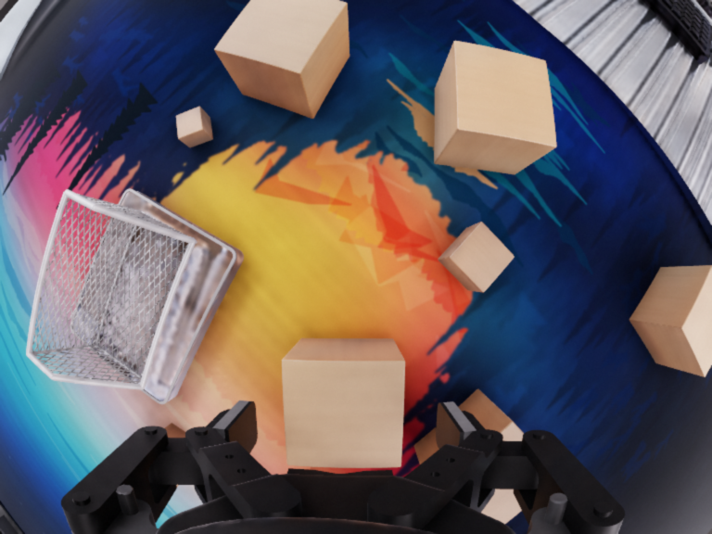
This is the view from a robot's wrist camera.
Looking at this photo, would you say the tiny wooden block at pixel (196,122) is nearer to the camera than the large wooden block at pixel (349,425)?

nope

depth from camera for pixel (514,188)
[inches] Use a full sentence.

Pixel (514,188) is at a depth of 8.8 inches.

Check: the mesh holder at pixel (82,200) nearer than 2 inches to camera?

nope

